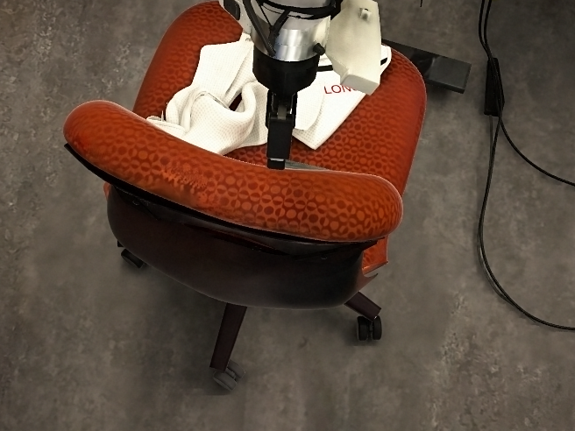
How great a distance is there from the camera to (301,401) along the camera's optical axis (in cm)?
225.0

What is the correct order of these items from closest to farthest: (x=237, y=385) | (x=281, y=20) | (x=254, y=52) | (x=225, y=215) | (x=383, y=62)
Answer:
(x=281, y=20), (x=254, y=52), (x=225, y=215), (x=383, y=62), (x=237, y=385)

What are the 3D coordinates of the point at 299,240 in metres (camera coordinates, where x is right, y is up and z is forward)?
(0.016, -0.034, 1.440)

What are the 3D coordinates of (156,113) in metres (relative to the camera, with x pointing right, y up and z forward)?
(-0.233, 0.182, 1.899)

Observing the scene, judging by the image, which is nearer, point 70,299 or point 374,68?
point 374,68

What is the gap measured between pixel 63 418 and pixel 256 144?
746mm

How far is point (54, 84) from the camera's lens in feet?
8.138

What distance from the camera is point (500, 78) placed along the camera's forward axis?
2.506 m

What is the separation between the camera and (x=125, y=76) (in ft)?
8.183

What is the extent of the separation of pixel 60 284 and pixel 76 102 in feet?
1.431

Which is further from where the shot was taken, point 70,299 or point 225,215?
point 70,299

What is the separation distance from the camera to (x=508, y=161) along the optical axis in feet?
8.063

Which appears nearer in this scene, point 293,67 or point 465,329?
point 293,67

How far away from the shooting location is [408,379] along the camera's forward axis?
2.274m

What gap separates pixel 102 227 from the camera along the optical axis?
7.761 ft

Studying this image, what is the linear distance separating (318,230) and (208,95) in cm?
59.3

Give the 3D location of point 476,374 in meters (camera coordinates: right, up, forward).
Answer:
(0.407, -0.343, 2.283)

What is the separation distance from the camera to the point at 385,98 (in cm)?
194.7

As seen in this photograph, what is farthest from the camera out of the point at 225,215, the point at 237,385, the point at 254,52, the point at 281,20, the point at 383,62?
the point at 237,385

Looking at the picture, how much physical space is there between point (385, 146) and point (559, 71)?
831mm

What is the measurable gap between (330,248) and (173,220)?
0.253m

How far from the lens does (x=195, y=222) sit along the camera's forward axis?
1.676 metres

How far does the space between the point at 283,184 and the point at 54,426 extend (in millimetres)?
1060
